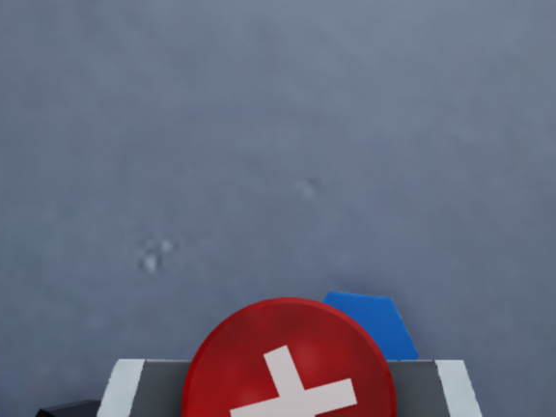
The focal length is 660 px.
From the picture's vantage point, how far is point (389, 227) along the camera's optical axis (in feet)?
0.693

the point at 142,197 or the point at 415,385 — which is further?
the point at 142,197

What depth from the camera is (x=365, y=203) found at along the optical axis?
21.3 centimetres

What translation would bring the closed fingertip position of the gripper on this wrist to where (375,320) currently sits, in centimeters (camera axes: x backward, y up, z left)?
(-5.3, 0.2, -2.3)

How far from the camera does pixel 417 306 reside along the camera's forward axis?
205 millimetres

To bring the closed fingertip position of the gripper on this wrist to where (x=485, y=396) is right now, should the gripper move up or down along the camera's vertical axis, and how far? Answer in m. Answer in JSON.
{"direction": "down", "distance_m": 0.026}

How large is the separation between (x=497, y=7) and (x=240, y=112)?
0.316 ft

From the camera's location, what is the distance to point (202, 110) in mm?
224

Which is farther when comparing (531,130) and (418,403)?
(531,130)

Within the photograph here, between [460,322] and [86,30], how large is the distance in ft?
0.528

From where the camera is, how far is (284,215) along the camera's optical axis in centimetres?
21.4

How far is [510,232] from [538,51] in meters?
0.064

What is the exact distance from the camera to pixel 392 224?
211 millimetres

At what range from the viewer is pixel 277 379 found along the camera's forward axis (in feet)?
0.309

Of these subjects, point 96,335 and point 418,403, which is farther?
point 96,335

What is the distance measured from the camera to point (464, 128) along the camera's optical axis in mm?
217

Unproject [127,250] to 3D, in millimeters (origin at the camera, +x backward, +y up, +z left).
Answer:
(-214, -14, 49)

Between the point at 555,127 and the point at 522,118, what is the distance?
0.036 ft

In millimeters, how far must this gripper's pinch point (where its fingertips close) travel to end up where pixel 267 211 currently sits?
100

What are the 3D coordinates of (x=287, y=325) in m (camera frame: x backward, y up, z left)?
(-0.096, -0.017, -0.001)

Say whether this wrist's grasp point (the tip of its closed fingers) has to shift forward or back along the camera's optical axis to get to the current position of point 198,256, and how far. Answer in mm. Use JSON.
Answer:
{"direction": "forward", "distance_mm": 93}

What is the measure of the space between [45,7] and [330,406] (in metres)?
0.196

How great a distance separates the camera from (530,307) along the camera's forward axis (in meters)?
0.203

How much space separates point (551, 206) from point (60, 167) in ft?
0.532

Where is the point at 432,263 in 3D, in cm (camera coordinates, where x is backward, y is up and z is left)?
(-20.8, -1.7, -4.9)
